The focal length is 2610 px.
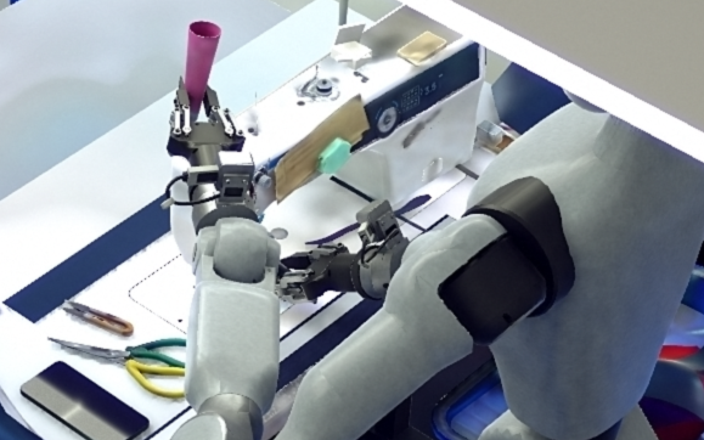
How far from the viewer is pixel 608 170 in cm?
272.6

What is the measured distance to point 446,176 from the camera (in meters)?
3.612

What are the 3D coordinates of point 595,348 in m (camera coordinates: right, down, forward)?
(0.263, 0.139, 2.834)

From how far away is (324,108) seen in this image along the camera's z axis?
3.354 metres

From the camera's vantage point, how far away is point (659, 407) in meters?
3.481

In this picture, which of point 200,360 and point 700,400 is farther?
point 700,400

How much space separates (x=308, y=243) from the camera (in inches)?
137.14

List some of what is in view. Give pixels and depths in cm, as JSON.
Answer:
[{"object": "dark rectangular slab", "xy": [46, 388], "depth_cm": 323.6}, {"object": "navy strap", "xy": [111, 252], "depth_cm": 344.7}]

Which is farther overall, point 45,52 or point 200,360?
point 45,52

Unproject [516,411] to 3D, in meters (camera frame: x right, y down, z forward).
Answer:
(0.187, 0.219, 2.983)

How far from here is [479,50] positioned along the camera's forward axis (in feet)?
11.546

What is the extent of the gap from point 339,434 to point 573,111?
1.513ft

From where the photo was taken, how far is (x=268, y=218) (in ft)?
11.560

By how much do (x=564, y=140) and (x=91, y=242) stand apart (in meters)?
0.879

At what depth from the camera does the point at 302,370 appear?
129.75 inches

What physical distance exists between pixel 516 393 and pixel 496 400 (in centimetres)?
64.3

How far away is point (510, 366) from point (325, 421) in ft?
1.017
